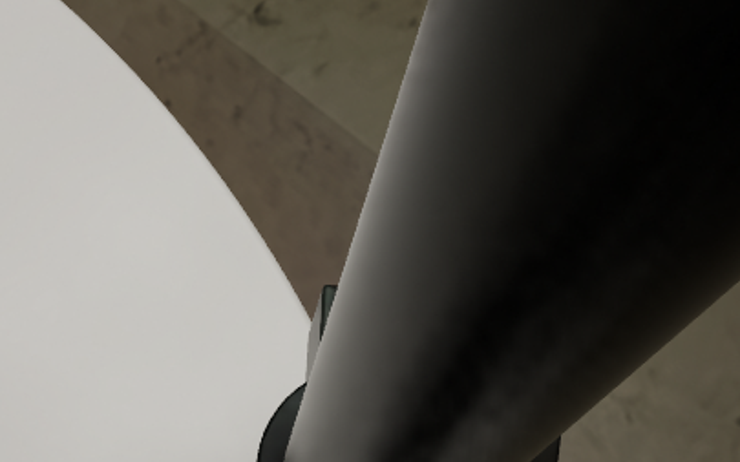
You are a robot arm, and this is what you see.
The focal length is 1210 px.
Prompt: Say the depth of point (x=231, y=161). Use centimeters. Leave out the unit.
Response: 119.9

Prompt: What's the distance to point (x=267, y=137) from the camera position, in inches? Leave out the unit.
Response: 47.8

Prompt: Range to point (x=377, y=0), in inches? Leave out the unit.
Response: 51.1

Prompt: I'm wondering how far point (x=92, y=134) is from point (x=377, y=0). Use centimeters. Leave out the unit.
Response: 91.5

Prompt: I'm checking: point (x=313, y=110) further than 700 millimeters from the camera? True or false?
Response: True.

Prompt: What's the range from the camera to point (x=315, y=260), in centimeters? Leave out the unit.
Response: 116.9

